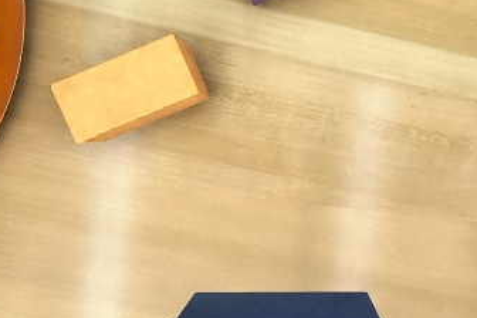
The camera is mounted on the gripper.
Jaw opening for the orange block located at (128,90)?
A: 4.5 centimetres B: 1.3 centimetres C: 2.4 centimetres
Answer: A: 4.5 centimetres
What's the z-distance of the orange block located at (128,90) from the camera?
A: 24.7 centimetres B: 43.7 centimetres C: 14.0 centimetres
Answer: A: 24.7 centimetres
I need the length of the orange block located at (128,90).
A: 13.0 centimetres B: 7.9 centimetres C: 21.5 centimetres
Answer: B: 7.9 centimetres
